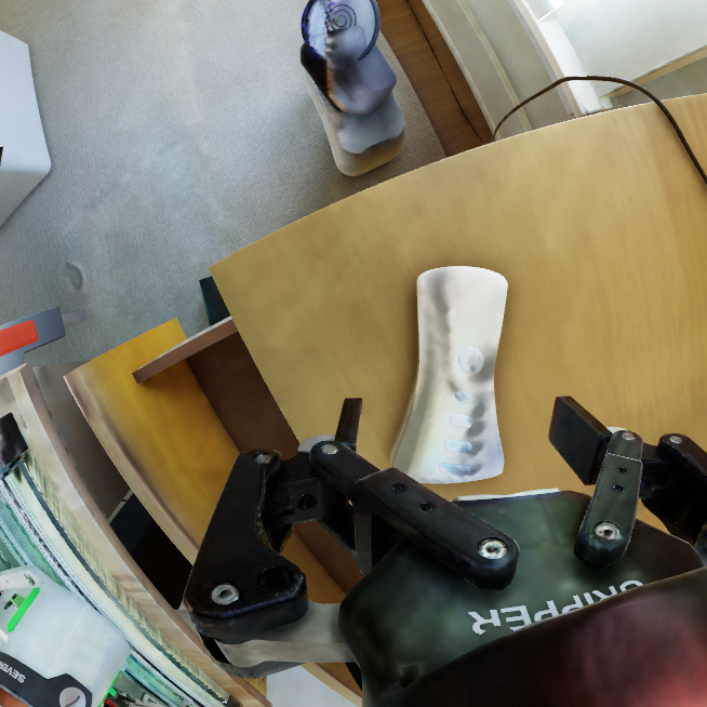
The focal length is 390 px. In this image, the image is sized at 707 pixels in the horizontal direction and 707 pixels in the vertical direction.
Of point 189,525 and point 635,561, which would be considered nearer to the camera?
point 635,561

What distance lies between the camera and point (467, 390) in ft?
0.61

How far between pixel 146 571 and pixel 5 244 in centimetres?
130.7

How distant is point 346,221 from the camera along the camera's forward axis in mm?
186

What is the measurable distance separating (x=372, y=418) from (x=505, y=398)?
3.04 inches

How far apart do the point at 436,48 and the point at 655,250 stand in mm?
923

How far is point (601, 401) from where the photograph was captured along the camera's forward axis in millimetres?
208

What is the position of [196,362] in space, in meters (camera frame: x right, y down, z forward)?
(-0.191, 0.012, 0.446)

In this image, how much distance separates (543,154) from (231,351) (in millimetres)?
377

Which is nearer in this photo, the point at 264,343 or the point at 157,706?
the point at 264,343

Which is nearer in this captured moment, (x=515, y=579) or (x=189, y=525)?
(x=515, y=579)

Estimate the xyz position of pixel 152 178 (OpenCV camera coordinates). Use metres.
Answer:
(-0.552, -0.463, 0.885)

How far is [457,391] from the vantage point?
186 mm

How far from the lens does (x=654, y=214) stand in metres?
0.17

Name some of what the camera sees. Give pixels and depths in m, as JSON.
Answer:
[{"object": "white controller", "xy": [463, 308], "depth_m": 0.175}, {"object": "upright appliance", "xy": [352, 125], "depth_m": 0.674}]

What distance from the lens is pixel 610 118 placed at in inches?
6.22

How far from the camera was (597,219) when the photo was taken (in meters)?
0.18

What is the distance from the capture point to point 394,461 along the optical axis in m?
0.20
